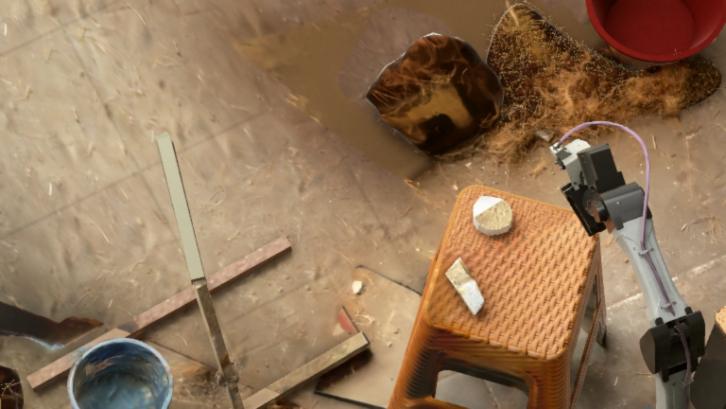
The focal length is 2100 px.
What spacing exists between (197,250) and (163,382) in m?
0.66

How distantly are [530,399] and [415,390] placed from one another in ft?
0.79

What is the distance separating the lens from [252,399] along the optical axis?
4295mm

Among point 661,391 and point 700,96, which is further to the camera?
point 700,96

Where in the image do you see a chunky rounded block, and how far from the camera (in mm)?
(496, 214), 3823 mm

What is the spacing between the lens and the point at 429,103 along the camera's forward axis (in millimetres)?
4482

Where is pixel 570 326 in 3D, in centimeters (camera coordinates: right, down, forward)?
(37.2, 21.8, 376.6)

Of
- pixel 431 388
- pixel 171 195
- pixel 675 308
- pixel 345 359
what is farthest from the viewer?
pixel 345 359

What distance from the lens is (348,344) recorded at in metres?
4.34

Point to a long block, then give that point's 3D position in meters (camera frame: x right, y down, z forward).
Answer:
[475, 295], at (0.200, 0.163, 3.756)

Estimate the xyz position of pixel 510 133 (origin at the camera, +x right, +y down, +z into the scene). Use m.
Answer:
(0.318, -0.153, 4.511)

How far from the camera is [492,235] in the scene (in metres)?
3.84

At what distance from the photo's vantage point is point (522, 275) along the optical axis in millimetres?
3810

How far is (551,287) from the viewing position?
3798 mm

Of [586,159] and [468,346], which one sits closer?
[586,159]

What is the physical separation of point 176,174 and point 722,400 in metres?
1.19

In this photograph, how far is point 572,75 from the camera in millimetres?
4548

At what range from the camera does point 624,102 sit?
14.903 ft

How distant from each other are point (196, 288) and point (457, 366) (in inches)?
21.75
